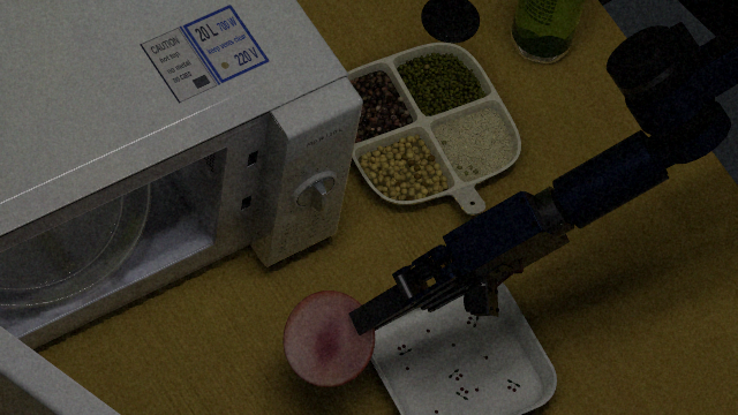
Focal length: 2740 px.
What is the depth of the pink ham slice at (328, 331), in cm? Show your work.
Actual size ~ 8.5 cm
Edge pixels: (328, 290), (328, 387)
Apparent size = 387 - 290 = 97 px
Depth = focal length * actual size / apparent size = 2740 * 8.5 / 97 = 240.1 cm
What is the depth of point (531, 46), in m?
2.69
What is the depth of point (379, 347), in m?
2.53
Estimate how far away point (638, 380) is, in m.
2.54
